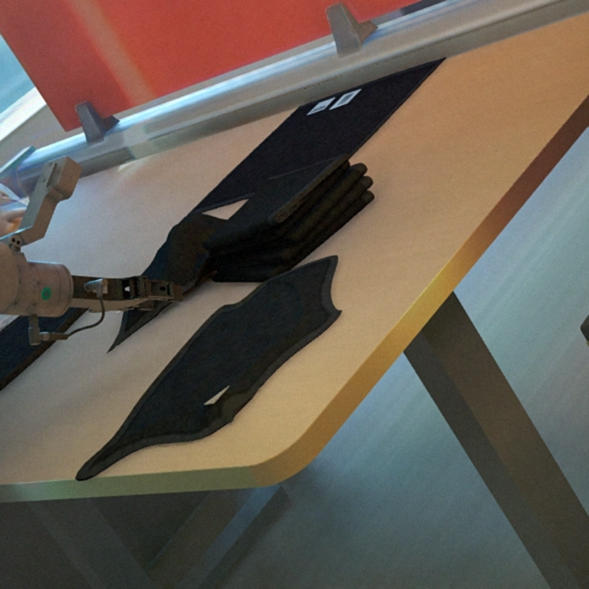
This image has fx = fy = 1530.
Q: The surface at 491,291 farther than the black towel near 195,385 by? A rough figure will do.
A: approximately 1.7 meters
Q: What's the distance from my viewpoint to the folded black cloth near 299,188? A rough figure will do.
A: approximately 1.8 meters
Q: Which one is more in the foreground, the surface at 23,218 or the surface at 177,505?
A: the surface at 23,218
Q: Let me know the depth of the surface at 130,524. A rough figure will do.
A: approximately 3.1 meters
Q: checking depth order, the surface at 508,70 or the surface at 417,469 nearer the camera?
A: the surface at 508,70
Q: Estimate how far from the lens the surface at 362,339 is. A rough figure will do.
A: approximately 1.5 meters
